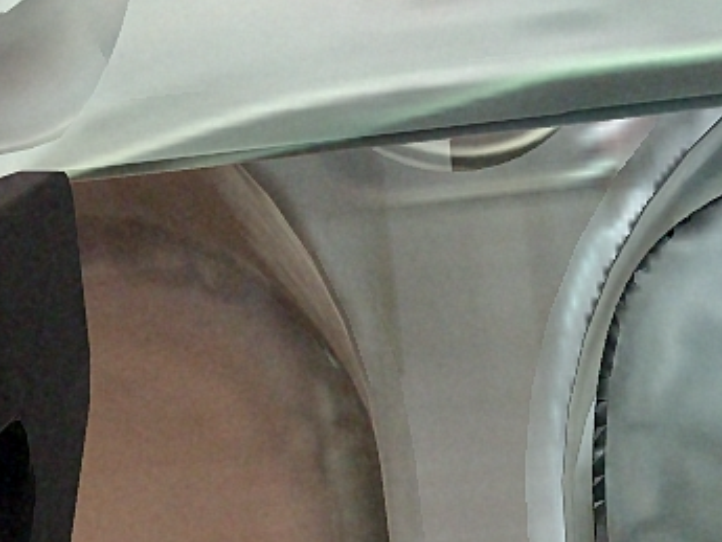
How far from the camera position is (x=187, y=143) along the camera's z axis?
19.6 cm

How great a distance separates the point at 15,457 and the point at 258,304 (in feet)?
1.156

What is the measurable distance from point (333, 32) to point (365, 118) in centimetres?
1.4

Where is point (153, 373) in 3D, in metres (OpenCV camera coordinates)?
(-0.057, 0.028, 0.441)

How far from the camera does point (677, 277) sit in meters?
0.284

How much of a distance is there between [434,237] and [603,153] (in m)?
0.031

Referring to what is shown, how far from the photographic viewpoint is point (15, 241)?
7.2cm

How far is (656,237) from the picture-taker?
305 millimetres

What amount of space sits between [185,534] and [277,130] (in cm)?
25.9

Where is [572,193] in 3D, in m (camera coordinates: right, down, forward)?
(0.034, -0.013, 0.258)

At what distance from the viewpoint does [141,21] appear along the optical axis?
7.16 inches

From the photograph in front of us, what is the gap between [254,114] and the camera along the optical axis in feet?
0.627

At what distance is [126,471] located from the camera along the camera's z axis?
440mm

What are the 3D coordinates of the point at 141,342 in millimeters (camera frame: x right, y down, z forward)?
(-60, 19, 442)

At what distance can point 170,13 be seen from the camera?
0.181 metres

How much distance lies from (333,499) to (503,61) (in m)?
0.256

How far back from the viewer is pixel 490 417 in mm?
253

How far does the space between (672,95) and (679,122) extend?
0.218 feet
